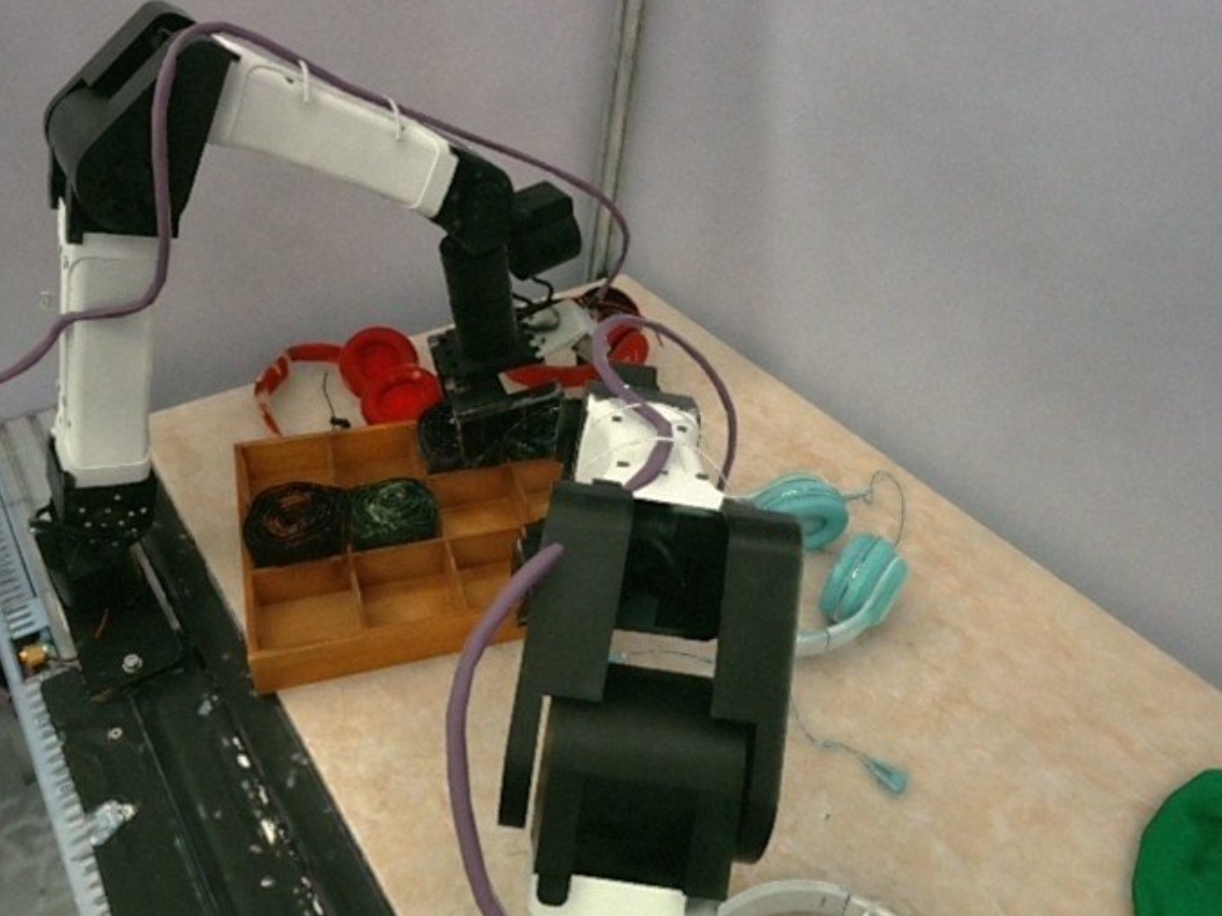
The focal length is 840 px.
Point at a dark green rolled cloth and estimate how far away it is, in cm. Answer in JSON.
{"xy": [381, 502], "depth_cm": 75.8}
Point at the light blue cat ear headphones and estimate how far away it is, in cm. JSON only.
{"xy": [859, 601], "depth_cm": 74.0}
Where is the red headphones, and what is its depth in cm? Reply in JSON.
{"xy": [375, 368], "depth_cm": 96.8}
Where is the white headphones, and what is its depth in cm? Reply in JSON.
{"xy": [837, 896], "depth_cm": 55.7}
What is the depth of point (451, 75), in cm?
97.1
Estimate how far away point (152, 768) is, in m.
0.616
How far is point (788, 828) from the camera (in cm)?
63.4
